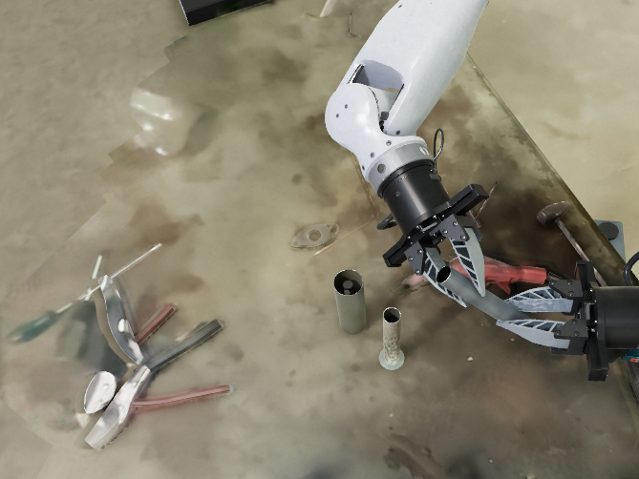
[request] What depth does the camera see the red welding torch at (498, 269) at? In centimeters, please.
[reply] 95.3 cm.
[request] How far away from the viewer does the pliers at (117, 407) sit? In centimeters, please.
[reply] 90.0 cm.
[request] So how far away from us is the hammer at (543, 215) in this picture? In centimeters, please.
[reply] 100.4 cm.
